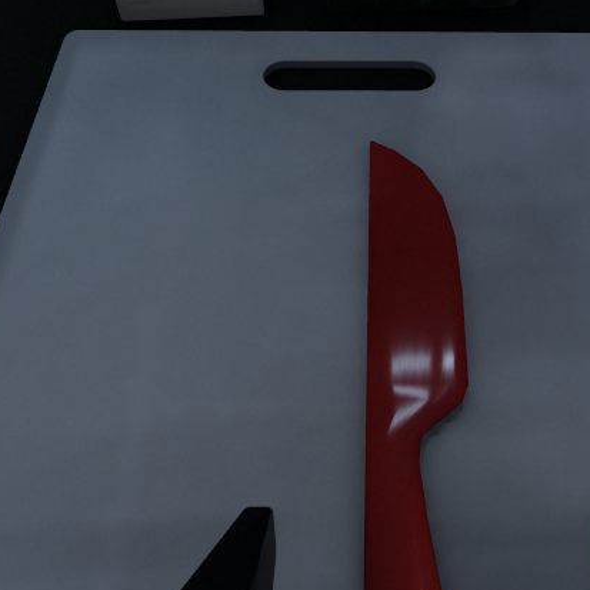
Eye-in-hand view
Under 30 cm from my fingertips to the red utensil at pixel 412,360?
yes
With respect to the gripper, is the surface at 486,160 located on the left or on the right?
right
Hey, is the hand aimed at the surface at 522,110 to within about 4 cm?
no
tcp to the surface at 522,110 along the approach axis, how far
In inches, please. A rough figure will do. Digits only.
9
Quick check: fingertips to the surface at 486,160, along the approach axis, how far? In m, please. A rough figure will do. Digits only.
0.20
